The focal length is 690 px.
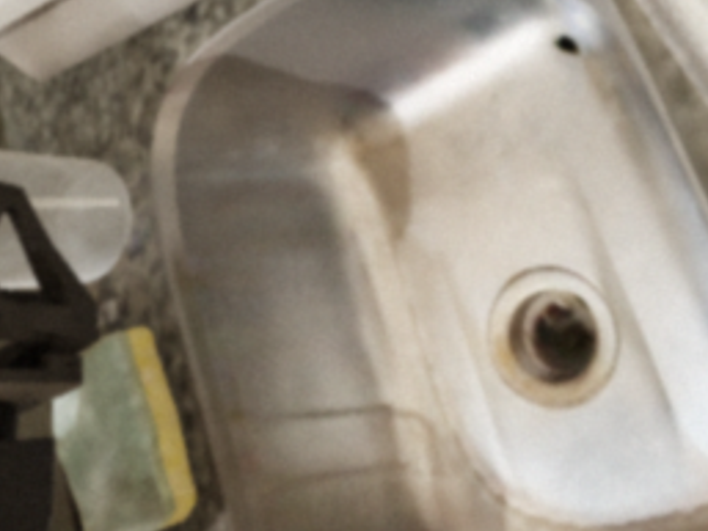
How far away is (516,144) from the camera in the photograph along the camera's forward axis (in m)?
0.480

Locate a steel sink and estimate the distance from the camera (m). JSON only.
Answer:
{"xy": [535, 438], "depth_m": 0.486}

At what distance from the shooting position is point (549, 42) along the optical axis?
0.452m

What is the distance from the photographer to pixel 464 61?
1.593 feet

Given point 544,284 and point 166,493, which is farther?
point 544,284

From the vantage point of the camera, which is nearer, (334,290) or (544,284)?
(544,284)

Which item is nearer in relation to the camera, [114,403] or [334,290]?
[114,403]

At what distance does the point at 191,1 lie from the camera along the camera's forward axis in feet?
1.372

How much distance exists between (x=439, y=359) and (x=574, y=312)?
0.103 m

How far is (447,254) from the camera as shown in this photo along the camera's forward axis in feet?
1.694

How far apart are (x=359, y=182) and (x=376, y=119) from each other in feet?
0.166

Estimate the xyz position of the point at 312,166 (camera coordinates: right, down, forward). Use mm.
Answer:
(-23, -76, 540)

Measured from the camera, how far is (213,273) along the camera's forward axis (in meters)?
0.465

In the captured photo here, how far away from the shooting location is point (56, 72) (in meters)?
0.483

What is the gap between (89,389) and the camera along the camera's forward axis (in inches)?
17.52

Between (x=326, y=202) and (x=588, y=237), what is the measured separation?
0.658 feet

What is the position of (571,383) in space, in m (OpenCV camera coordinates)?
(0.154, 0.082, 0.472)

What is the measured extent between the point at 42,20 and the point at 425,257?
0.282 m
